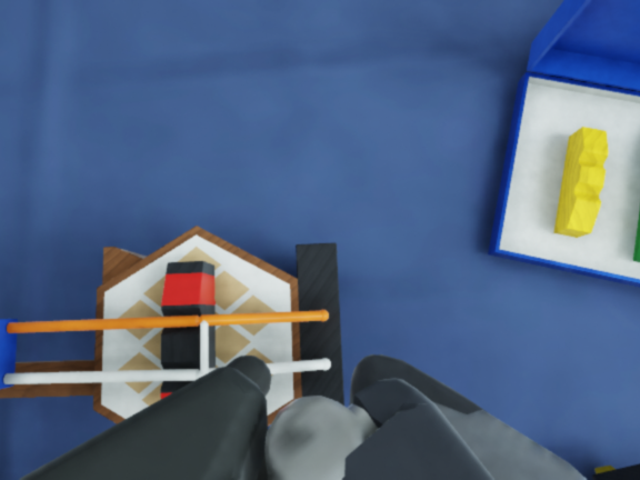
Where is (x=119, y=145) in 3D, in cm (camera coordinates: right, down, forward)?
(-11.6, -5.5, 26.5)

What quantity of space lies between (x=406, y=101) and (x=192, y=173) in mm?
127

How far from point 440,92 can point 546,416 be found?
180 mm

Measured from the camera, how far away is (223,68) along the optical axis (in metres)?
0.270

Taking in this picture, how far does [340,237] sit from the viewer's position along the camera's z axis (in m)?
0.253

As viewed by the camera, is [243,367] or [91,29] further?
[91,29]

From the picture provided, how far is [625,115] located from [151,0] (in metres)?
0.278

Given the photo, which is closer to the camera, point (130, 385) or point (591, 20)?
point (130, 385)

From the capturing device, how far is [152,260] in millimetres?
164

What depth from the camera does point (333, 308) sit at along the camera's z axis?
16.0cm

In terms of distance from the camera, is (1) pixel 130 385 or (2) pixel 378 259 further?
(2) pixel 378 259

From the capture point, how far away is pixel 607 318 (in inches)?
9.54

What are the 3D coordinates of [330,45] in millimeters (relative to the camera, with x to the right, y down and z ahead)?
(6, -114, 271)

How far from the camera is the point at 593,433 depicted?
23.5 cm

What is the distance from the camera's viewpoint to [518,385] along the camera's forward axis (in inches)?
9.41

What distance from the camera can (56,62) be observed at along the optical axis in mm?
274

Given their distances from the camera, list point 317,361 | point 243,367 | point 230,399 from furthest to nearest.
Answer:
point 317,361 → point 243,367 → point 230,399

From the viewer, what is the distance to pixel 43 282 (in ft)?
0.832

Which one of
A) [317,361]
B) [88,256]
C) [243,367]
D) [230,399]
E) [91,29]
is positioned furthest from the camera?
[91,29]

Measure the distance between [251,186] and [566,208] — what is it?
0.539 feet

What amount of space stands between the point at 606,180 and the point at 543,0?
0.111 m

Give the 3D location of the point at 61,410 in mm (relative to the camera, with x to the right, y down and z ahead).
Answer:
(-137, 91, 243)

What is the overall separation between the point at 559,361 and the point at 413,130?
143mm
